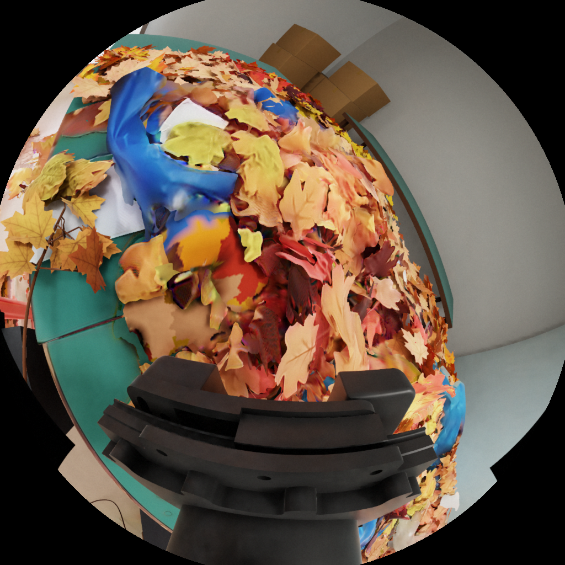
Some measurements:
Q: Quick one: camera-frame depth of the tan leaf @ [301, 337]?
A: roughly 20.1 cm
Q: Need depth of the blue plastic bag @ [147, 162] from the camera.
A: roughly 15.1 cm
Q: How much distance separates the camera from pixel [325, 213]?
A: roughly 27.7 cm
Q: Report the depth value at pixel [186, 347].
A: roughly 19.6 cm
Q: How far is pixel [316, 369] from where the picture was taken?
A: roughly 23.0 cm
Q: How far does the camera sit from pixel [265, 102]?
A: roughly 42.1 cm
